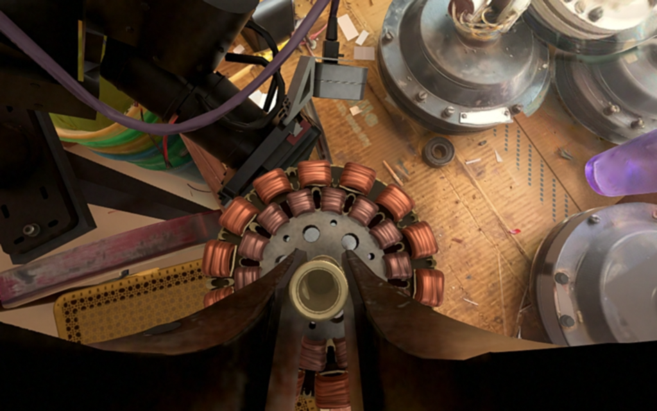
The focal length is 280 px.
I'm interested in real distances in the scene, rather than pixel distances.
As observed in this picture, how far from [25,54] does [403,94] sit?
0.273 m

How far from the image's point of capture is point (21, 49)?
131 mm

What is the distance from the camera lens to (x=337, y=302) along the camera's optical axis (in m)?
0.064

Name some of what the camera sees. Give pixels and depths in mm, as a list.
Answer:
- pale paper slip (346, 23): 357 mm
- ball bearing (426, 153): 319 mm

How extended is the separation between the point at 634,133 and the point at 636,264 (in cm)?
15.2

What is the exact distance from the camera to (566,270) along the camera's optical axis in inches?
10.17

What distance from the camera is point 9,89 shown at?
0.146m

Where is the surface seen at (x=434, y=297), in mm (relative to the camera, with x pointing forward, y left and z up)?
(137, -53, -46)

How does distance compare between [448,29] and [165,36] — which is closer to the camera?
[165,36]

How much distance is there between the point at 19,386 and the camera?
13mm

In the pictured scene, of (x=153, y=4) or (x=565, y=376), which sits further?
(x=153, y=4)

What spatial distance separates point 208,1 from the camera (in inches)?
5.03

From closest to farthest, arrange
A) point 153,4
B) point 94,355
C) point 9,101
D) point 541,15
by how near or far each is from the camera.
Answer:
point 94,355 < point 153,4 < point 9,101 < point 541,15

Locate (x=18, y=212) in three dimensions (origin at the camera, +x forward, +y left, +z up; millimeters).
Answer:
(281, 315, -7)

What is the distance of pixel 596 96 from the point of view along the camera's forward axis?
0.297 m

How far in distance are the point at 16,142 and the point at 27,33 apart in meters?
0.209

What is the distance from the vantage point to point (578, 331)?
0.250 m

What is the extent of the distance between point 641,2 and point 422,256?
312 millimetres
